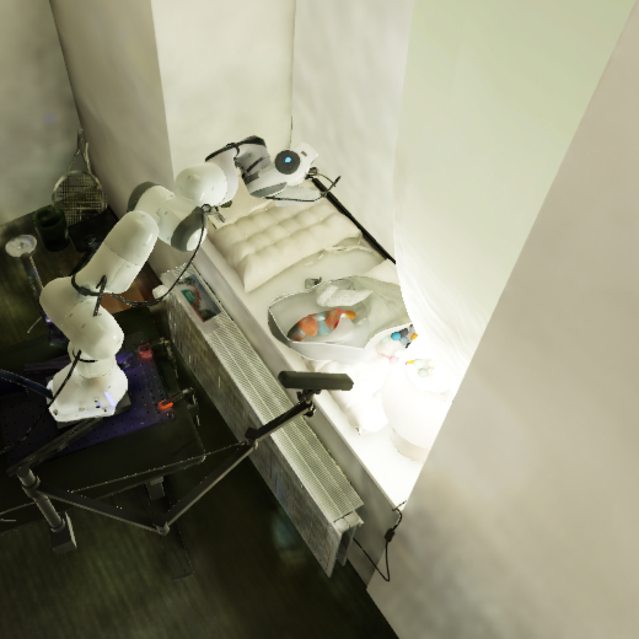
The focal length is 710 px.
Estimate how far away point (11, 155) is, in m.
3.21
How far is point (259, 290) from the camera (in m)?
2.24
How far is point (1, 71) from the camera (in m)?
2.91
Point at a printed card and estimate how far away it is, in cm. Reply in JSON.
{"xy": [194, 296], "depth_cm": 248.6}
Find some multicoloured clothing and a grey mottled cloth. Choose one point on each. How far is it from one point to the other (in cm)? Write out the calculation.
Multicoloured clothing: at (304, 329), depth ≈ 201.5 cm
Grey mottled cloth: at (329, 293), depth ≈ 206.0 cm
Difference in the image plane ≈ 13.0 cm
Depth difference = 206.0 − 201.5 = 4.5 cm
Straight-line distance = √(difference in the image plane² + depth difference²) = √(13.0² + 4.5²) = 13.8 cm
